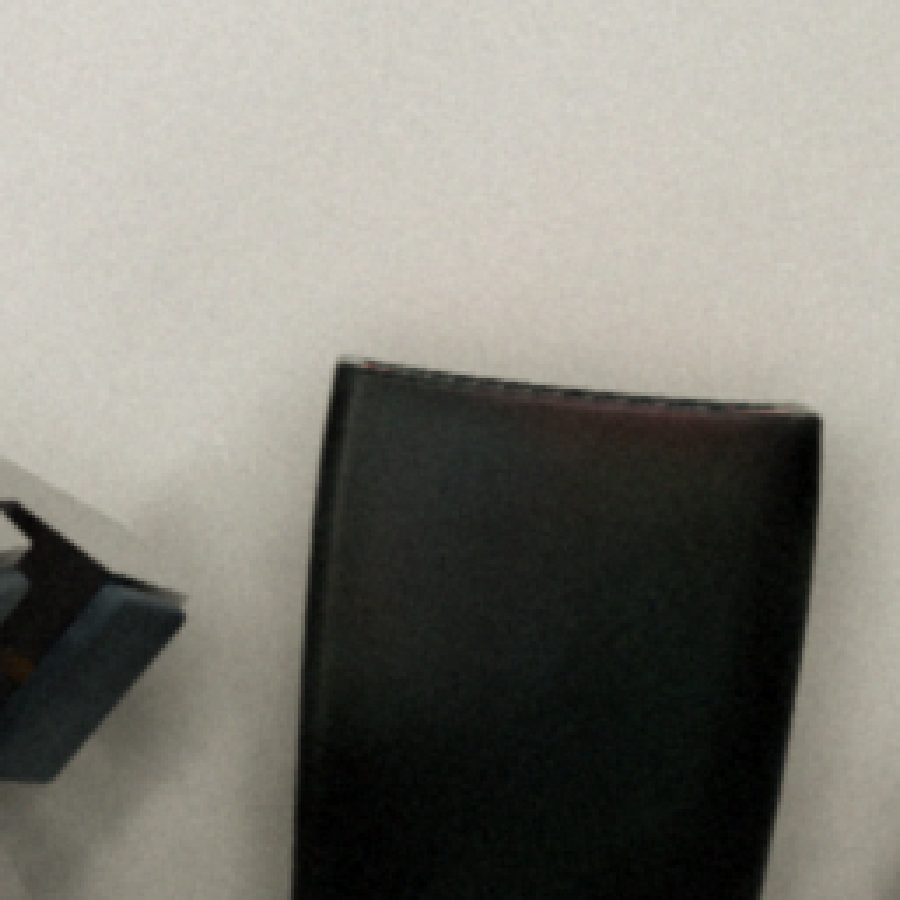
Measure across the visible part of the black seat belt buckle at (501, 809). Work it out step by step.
Physical size ≈ 4.8 cm
Opposite edges: (294, 787), (773, 839)
Apparent size = √((773 - 294)² + (839 - 787)²) = 482 px
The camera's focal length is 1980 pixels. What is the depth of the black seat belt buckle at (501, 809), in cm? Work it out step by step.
Depth = focal length × physical size / apparent size = 1980 × 4.8 / 482 = 19.7 cm
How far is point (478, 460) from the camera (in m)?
0.191
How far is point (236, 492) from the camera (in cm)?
22.2
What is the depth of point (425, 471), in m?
0.190
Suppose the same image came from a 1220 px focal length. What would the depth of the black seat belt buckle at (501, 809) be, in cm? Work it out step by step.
Depth = focal length × physical size / apparent size = 1220 × 4.8 / 482 = 12.1 cm
